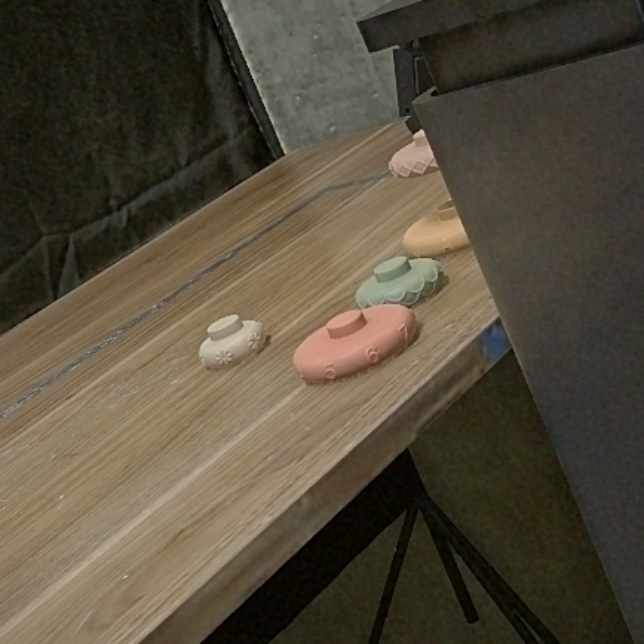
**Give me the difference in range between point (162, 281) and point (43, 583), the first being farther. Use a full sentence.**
Compared with point (43, 583), point (162, 281) is farther from the lens by 0.611 metres.

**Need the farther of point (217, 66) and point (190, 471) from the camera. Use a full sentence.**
Between point (217, 66) and point (190, 471), the more distant from the lens is point (217, 66).

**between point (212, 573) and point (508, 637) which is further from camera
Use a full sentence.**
From the camera's viewpoint, the farther of point (212, 573) and point (508, 637) is point (508, 637).

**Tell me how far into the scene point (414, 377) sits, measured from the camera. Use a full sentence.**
From the viewpoint of this photo, point (414, 377) is 0.849 metres away.

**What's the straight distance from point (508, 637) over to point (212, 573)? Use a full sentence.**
The distance from point (508, 637) to point (212, 573) is 1.391 metres.

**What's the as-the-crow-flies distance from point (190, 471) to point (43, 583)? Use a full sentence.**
The Euclidean distance from point (190, 471) to point (43, 583) measures 0.117 metres.

